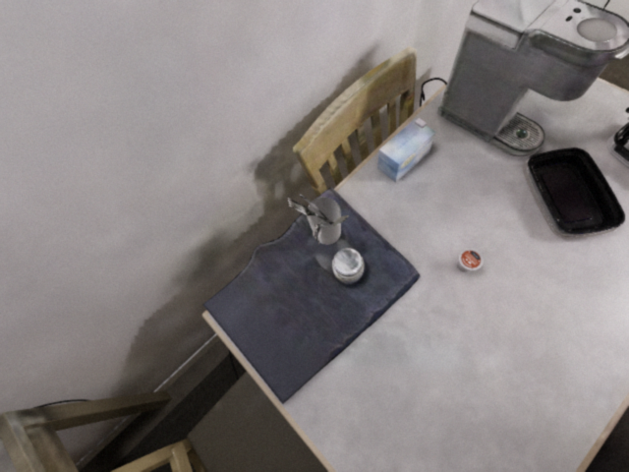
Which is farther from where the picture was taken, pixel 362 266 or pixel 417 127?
pixel 417 127

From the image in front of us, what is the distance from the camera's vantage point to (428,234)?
2.563 feet

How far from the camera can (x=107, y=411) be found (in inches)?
41.48

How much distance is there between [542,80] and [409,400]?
0.698 m

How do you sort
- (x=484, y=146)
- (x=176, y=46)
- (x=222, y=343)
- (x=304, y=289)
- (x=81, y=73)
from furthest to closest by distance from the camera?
(x=222, y=343)
(x=484, y=146)
(x=304, y=289)
(x=176, y=46)
(x=81, y=73)

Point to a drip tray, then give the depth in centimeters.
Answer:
(522, 135), 82.8 centimeters

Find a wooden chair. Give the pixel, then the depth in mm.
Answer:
[323,140], 799 mm

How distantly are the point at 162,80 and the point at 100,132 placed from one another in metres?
0.130

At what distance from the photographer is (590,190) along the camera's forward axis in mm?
761

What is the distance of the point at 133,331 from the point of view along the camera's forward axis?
37.80 inches

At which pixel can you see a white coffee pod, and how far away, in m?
(467, 263), 0.699 m

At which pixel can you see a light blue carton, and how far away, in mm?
[406, 149], 782 mm

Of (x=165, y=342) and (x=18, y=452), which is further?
(x=165, y=342)

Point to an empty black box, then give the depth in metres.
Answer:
(573,206), 0.754 metres

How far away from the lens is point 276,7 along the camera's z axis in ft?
1.921

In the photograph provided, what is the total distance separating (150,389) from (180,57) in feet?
4.360

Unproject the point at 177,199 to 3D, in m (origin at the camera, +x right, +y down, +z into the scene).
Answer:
(-0.312, -0.084, 0.728)

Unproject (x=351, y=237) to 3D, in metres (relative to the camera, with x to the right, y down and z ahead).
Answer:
(0.092, 0.004, 0.798)

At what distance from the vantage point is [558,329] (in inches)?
26.38

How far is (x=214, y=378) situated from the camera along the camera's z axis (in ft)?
4.701

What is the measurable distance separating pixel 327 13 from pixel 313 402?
0.824 meters

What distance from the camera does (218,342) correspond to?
4.889 feet

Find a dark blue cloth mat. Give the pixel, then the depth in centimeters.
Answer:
[285, 344], 72.1 centimeters
